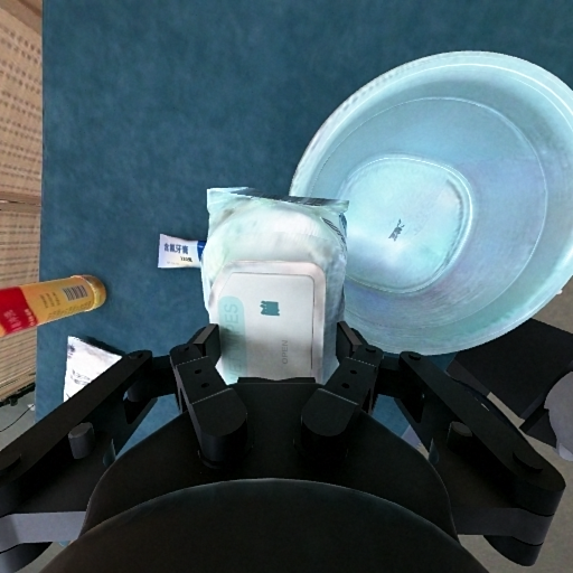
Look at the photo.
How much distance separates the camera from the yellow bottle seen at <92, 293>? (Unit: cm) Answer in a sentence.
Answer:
The distance between the lens and the yellow bottle seen at <92, 293> is 35.5 cm.
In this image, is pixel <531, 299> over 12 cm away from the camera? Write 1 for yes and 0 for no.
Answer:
1
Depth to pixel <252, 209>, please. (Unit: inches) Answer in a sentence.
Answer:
The estimated depth of pixel <252, 209> from the camera is 6.2 in.
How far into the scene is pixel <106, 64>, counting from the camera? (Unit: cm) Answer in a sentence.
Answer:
Pixel <106, 64> has a depth from the camera of 29.6 cm.
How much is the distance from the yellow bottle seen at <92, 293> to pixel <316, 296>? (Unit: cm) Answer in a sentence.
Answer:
Measured in 3D, the distance from the yellow bottle seen at <92, 293> to pixel <316, 296> is 41.4 cm.
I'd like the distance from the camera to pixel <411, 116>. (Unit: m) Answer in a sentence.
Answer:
The camera sees pixel <411, 116> at a depth of 0.215 m.
